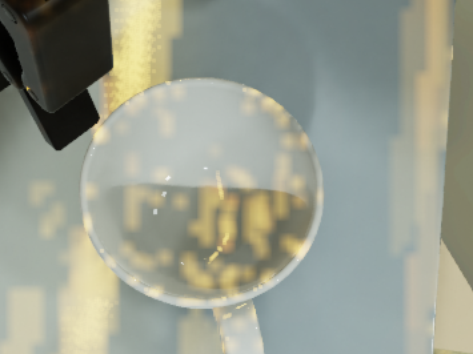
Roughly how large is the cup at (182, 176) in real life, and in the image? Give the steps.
Real size ≈ 10.6 cm
Opposite edges: (109, 114), (292, 269)
Size in the image = √((292 - 109)² + (269 - 114)²) = 240 px
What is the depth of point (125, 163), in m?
0.399
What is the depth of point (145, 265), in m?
0.404
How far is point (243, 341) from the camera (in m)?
0.360
